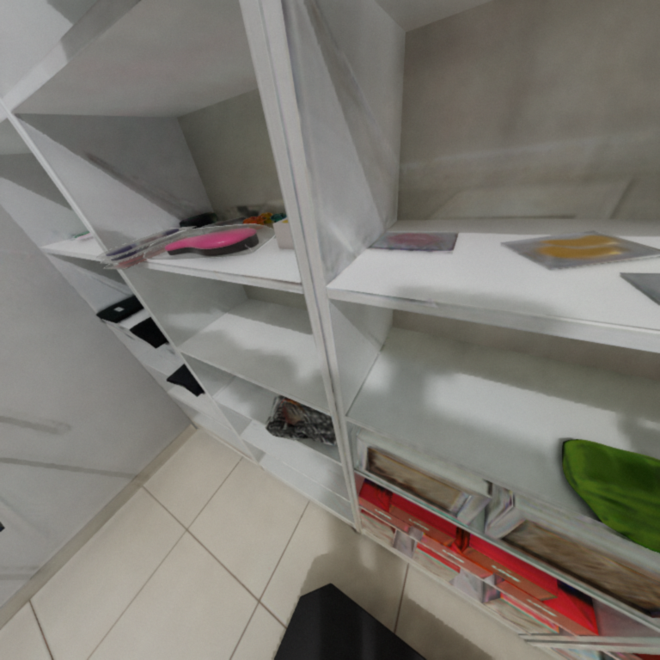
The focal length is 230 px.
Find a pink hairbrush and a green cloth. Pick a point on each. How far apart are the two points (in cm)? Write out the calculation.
Pink hairbrush: at (236, 235), depth ≈ 36.2 cm
Green cloth: at (616, 492), depth ≈ 25.8 cm
Gap across the image ≈ 56.8 cm
Depth gap = 36.2 - 25.8 = 10.4 cm
Total distance = √(gap across the image² + depth gap²) = √(56.8² + 10.4²) = 57.7 cm
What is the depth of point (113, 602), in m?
0.845
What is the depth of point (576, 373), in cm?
42.0
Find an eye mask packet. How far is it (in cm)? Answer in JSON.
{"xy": [546, 248], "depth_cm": 25.4}
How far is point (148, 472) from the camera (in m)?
1.167
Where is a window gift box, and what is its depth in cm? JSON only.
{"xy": [565, 552], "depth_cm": 35.2}
